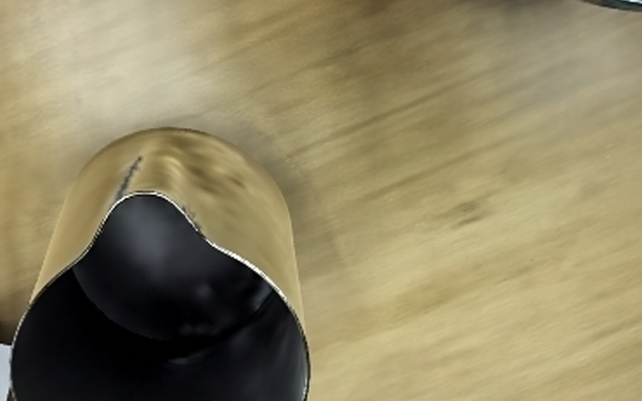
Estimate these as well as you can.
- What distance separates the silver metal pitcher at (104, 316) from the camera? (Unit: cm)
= 26.1
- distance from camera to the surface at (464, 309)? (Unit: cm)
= 27.7
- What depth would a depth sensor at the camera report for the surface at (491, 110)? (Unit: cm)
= 25.6
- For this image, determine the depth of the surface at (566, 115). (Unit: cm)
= 25.9
